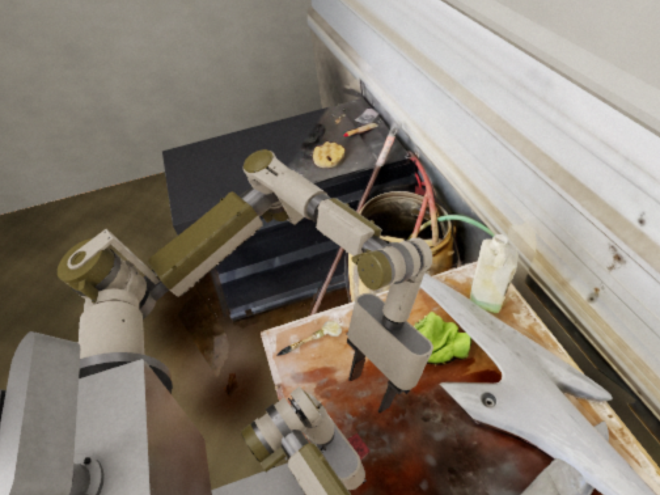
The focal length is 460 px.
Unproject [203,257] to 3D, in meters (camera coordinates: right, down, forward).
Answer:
(-0.234, 0.018, 0.845)

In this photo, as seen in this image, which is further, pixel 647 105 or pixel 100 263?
pixel 647 105

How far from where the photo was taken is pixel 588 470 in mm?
911

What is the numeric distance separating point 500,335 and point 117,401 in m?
0.889

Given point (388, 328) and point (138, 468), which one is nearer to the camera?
point (138, 468)

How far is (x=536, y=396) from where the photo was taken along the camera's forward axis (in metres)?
1.012

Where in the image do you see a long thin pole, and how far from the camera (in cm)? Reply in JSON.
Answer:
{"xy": [389, 138], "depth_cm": 182.1}

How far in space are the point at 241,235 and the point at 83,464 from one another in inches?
18.86

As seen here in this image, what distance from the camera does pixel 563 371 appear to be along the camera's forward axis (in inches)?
41.81

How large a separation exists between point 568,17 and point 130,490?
1.148 meters

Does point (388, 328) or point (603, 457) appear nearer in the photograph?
point (388, 328)

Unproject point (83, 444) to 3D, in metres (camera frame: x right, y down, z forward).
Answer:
(-0.277, 0.221, 0.507)

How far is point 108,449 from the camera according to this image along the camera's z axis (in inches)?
19.70

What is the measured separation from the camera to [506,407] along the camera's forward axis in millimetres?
1008

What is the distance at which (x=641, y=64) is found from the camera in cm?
86.6

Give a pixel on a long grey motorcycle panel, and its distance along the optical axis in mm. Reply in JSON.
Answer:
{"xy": [536, 375], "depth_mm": 1045}

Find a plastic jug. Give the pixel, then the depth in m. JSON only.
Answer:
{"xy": [486, 291], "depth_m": 1.190}

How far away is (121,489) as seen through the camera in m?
0.471

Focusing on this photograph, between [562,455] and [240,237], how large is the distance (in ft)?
2.579

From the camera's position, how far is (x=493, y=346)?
109.5cm
